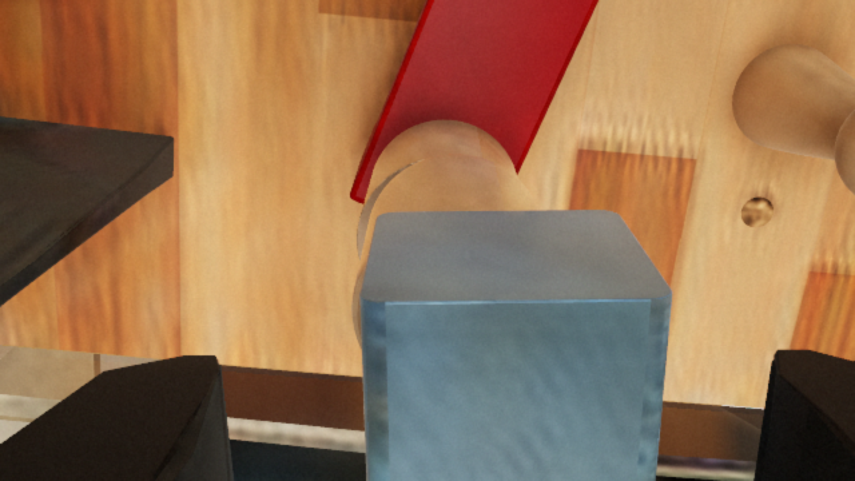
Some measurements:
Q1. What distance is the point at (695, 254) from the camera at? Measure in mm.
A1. around 206 millimetres

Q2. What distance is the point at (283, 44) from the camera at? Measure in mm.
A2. around 190 millimetres

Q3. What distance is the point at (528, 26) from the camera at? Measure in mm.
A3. around 159 millimetres

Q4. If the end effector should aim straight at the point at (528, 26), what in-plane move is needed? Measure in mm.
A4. 12 millimetres right / 33 millimetres up

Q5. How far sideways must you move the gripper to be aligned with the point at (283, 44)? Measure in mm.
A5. 39 millimetres left

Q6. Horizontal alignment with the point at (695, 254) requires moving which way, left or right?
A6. right

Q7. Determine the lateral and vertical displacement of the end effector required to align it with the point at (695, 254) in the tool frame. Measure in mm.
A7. 58 millimetres right / 23 millimetres down

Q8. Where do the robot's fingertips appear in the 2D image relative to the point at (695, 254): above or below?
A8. below

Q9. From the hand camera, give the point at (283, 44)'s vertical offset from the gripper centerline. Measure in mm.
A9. 26 millimetres up

